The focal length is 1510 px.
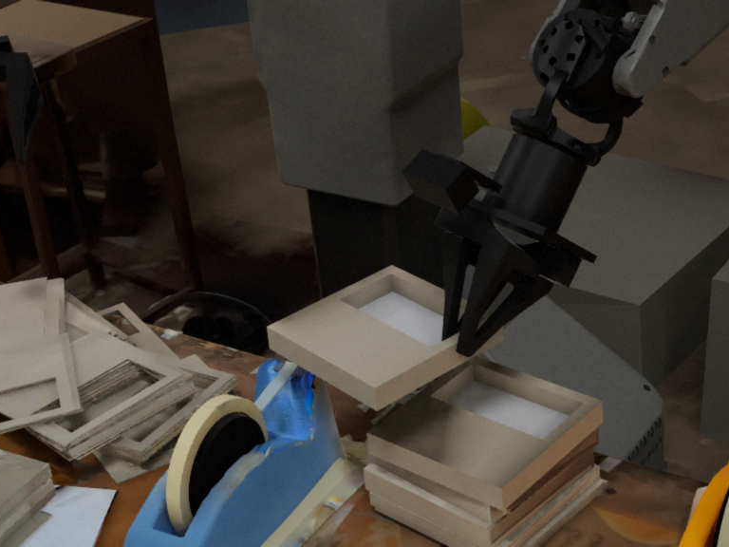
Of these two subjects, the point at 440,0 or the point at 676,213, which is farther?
the point at 676,213

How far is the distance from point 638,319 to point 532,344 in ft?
2.065

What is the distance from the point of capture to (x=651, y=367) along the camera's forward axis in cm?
268.7

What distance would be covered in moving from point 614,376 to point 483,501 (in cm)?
106.7

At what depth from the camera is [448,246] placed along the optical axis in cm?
104.6

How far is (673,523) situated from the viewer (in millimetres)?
1068

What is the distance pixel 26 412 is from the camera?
1199 millimetres

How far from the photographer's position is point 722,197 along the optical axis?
2.912 metres

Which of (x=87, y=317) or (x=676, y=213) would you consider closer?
(x=87, y=317)

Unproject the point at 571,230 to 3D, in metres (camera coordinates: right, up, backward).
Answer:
(0.393, 0.082, -2.864)

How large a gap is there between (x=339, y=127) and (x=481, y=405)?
614mm

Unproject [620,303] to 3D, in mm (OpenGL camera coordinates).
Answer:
(444, -52, -2623)

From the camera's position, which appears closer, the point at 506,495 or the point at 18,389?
the point at 506,495

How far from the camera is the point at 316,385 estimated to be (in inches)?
44.13

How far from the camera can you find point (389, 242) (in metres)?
1.726

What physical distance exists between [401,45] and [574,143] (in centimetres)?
59.0

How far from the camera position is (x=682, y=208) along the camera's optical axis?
2.891m

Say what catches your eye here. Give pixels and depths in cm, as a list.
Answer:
- shallow box (382, 332): 106.9 cm
